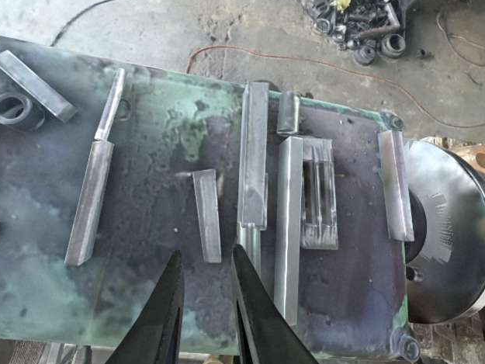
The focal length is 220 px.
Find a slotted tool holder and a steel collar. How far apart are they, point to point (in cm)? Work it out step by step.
Slotted tool holder: at (316, 212), depth ≈ 13.5 cm
Steel collar: at (6, 116), depth ≈ 12.5 cm
Difference in the image plane ≈ 18.9 cm
Depth difference = 13.5 − 12.5 = 1.0 cm
Straight-line distance = √(difference in the image plane² + depth difference²) = √(18.9² + 1.0²) = 18.9 cm
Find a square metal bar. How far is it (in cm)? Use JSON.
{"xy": [285, 237], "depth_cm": 12.6}
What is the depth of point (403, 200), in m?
0.148
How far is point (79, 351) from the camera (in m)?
0.172
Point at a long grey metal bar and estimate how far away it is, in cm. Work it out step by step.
Location: (255, 182)
Edges: (239, 179), (264, 180)
Size in pixels = √((264 − 239)² + (180 − 179)²) = 25 px
Physical size ≈ 1.6 cm
Distance from the camera = focal length × physical size ÷ size in pixels = 220 × 1.6 ÷ 25 = 14.1 cm
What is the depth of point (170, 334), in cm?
6.2
